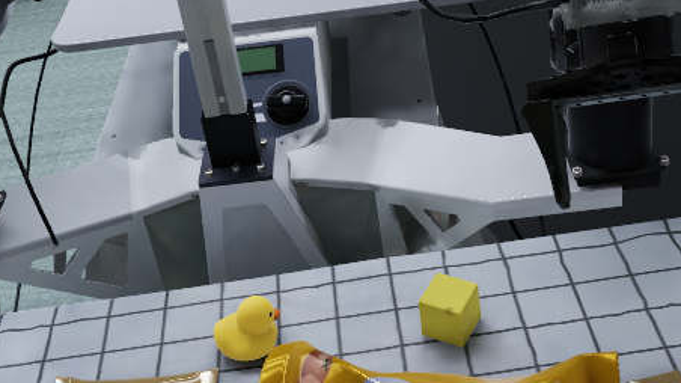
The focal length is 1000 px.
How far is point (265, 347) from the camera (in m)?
0.77
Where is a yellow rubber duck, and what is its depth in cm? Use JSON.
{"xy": [243, 330], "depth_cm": 77.0}
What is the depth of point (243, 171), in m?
0.95
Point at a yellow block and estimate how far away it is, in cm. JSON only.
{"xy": [443, 315], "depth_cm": 74.8}
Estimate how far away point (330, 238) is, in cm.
106.8
